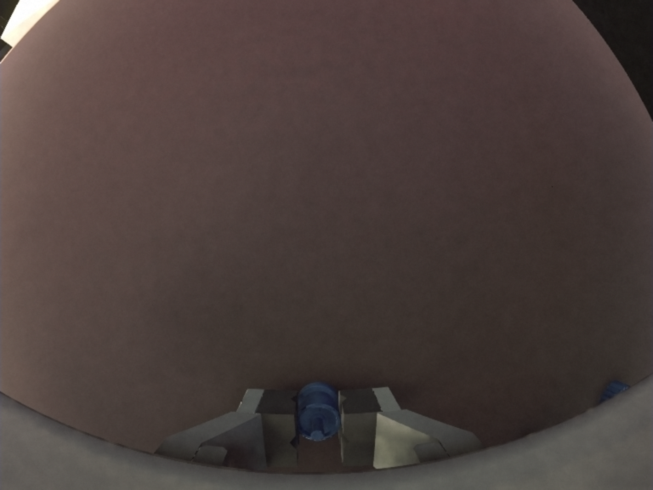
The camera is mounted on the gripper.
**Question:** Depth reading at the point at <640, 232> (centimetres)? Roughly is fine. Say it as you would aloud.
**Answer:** Ten centimetres.

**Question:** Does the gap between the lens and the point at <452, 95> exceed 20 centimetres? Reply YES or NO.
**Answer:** NO.

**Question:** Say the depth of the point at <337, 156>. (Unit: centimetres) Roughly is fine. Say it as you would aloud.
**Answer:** Nine centimetres.

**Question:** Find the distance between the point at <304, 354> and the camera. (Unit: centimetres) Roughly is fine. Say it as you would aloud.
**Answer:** Nine centimetres.

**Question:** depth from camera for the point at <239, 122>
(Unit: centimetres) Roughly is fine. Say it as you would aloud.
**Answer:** Nine centimetres.

